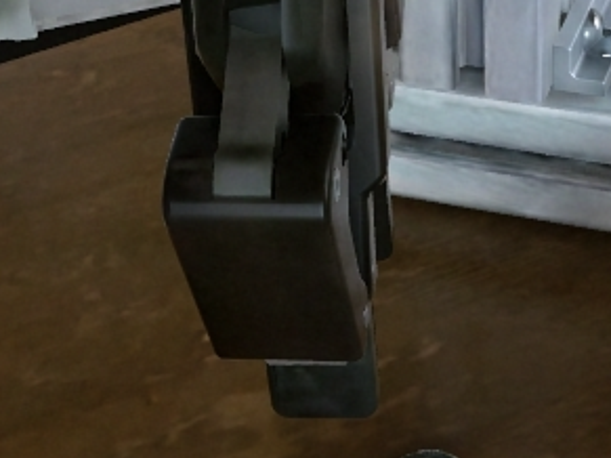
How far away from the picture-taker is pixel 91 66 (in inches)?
23.04

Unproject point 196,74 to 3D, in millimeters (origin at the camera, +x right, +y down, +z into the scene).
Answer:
(-19, -28, 322)

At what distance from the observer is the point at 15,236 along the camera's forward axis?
51.9 cm

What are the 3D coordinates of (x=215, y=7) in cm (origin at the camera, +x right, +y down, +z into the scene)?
(-1.5, -3.6, 29.0)

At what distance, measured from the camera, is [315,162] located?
0.281 meters

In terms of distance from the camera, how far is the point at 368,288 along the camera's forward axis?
33.9cm

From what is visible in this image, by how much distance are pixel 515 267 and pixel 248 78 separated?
21.4 centimetres

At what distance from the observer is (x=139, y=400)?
463mm

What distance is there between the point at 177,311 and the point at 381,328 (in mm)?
56

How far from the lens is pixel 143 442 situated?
451 millimetres

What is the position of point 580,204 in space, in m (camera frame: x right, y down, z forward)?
(0.074, -0.007, 0.495)

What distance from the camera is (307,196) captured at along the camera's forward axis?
0.279m

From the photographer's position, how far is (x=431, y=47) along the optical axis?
0.480m

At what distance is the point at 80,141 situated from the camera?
0.553 meters
